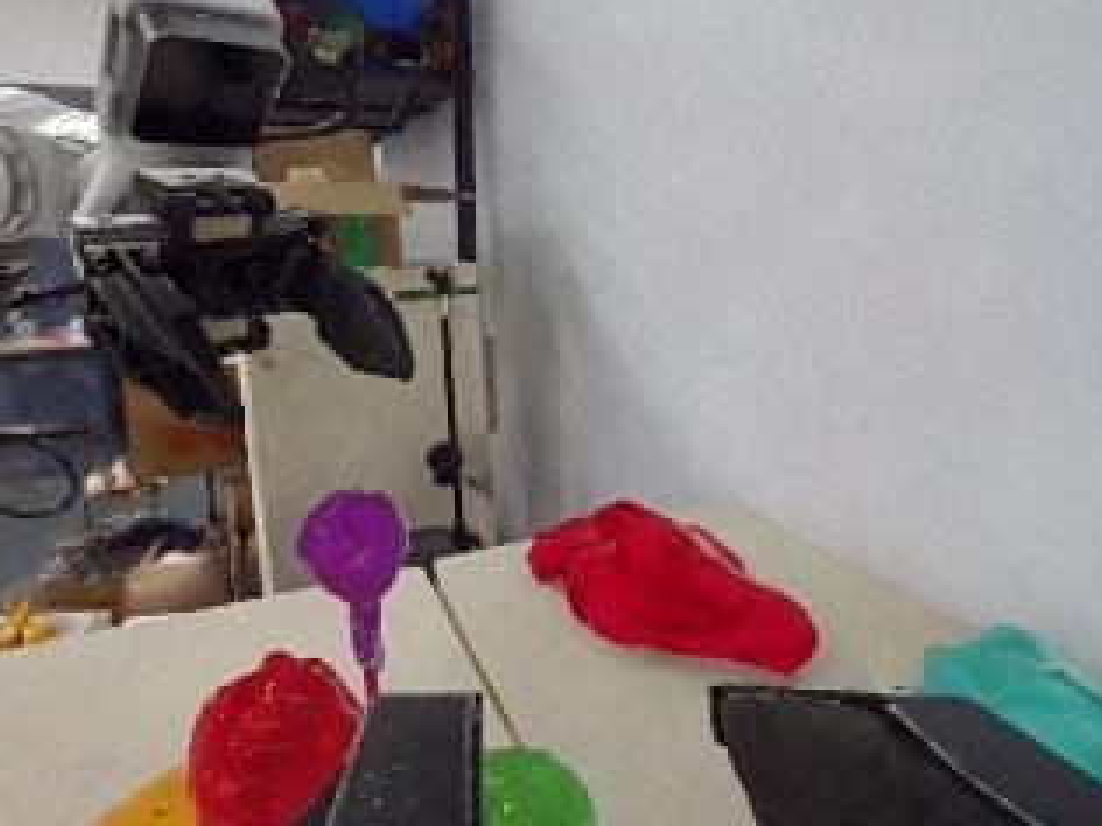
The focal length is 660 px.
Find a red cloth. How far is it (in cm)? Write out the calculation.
Pixel: (655, 579)
Opposite edges: (532, 538), (817, 644)
Size in the image = sqrt((817 - 532)**2 + (644 - 538)**2) = 304 px
True size ~ 26.6 cm
Distance from the camera = focal length * true size / size in the image = 660 * 26.6 / 304 = 57.8 cm
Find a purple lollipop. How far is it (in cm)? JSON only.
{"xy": [330, 540], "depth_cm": 15.5}
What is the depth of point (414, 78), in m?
1.398
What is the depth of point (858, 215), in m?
0.653
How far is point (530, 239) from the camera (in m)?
1.358
